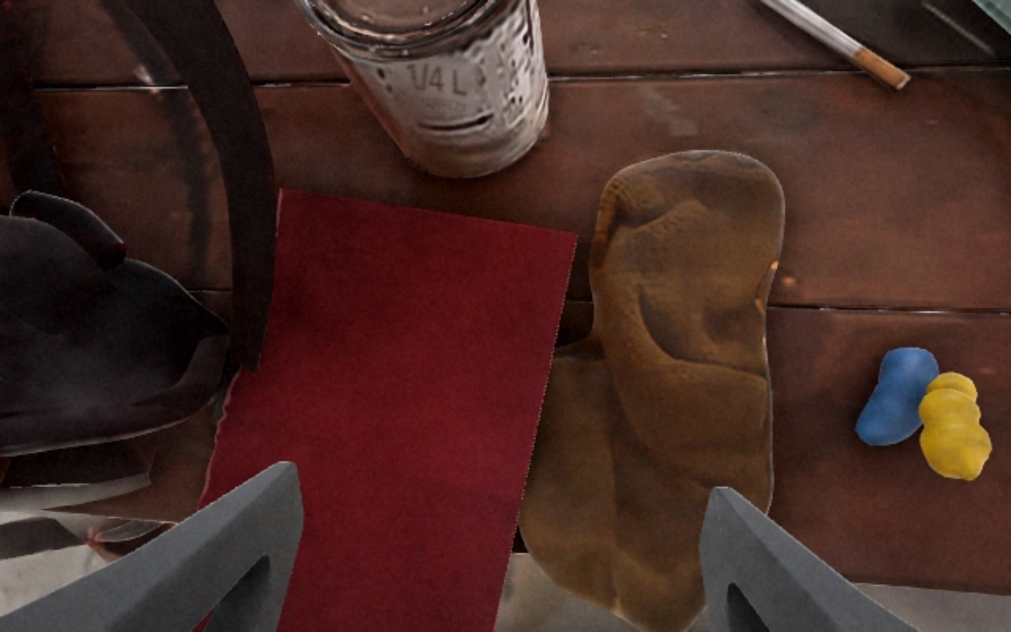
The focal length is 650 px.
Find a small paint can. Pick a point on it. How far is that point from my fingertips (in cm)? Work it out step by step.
Where the fingertips would meet: at (501, 502), depth ≈ 11.0 cm
Small paint can: at (458, 125), depth ≈ 25.4 cm
Ahead = object depth - fingertip depth = 25.4 - 11.0 = 14.4 cm
Right of the fingertips ≈ -1.8 cm
Down from the fingertips ≈ -10.6 cm
Distance = √(ahead² + right² + down²) = √(14.4² + (-1.8)² + (-10.6)²) = 18.0 cm
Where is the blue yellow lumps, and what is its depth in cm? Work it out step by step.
Location: (912, 378)
Edges: (875, 387), (988, 435)
Apparent size = √((988 - 875)² + (435 - 387)²) = 123 px
True size ≈ 4.2 cm
Depth = focal length · true size / apparent size = 650 · 4.2 / 123 = 22.2 cm
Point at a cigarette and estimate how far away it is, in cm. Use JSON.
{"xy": [871, 59], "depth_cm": 28.4}
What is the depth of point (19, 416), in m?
0.19
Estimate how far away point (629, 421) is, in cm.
26.0
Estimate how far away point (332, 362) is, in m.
0.29
